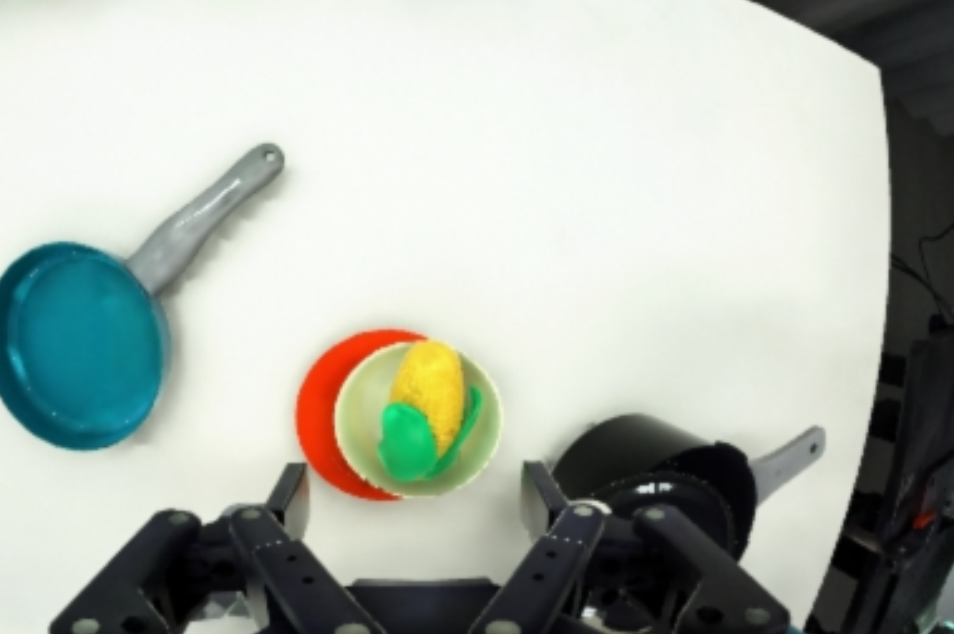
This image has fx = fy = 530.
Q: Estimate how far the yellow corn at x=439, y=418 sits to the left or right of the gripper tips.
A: right by 0.012 metres
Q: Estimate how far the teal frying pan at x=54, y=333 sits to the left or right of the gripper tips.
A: left by 0.205 metres
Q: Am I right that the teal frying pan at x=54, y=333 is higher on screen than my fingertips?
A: yes
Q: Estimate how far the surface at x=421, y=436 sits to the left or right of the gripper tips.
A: right by 0.004 metres
